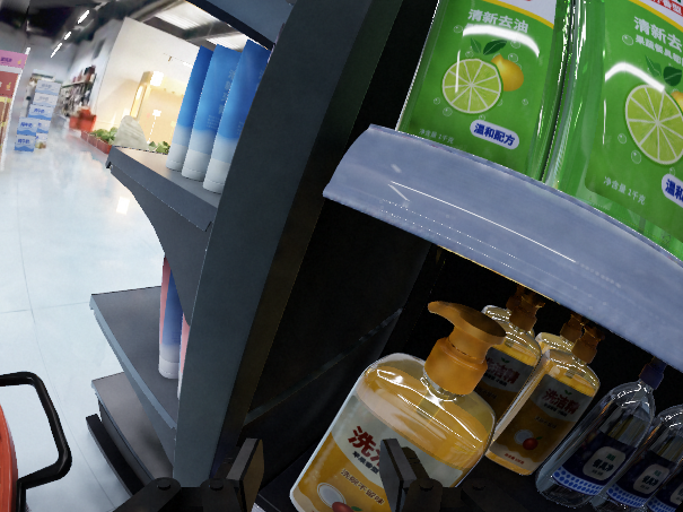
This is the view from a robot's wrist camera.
> to get to the point at 332,153, which way does the gripper go and how far on each axis
Measure in centimetres.
0.6 centimeters to the right, then 15.2 centimeters up, then 2.1 centimeters forward
> Distance of the point at 241,362 from the gripper fingertips? Measure in centimetres.
8.1 centimeters
> How far does the point at 414,322 sit to either side of the jaws? Measure in centimetres.
17.0 centimeters to the right
> Would moving the gripper 80 centimeters in its pointing direction leave it still before the point at 414,322? Write 1 for yes and 0 for no.
0
